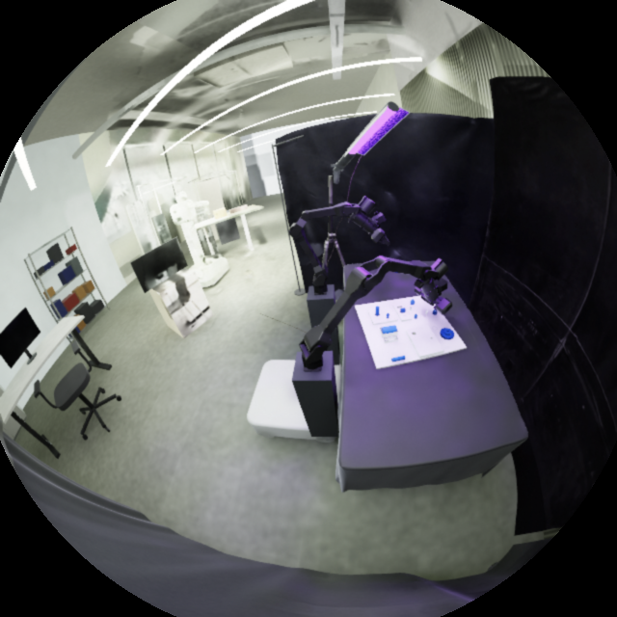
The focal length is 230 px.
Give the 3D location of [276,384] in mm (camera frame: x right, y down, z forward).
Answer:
(-205, 479, 1402)

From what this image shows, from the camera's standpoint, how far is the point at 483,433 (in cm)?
47.3

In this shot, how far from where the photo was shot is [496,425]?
18.74 inches

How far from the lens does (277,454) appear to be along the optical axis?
1212 mm

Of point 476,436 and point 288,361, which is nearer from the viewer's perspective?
point 476,436

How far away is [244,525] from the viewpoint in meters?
0.83

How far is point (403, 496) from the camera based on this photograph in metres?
0.87

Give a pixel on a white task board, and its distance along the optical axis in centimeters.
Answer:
(410,335), 83.9 centimeters

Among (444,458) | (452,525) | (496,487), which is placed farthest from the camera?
(496,487)

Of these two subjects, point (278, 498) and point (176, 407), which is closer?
point (278, 498)

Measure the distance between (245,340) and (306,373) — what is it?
145.9cm

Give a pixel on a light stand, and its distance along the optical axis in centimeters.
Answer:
(379,126), 61.1 centimeters

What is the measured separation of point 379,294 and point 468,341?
0.50m

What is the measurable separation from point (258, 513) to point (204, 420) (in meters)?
0.79

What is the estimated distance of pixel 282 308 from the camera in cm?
247.2

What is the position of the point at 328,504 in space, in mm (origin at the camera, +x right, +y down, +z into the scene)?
(106, 1048, 921)

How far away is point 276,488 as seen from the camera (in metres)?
1.03

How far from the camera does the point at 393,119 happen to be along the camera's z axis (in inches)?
22.19

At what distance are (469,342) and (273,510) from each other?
1.29 m
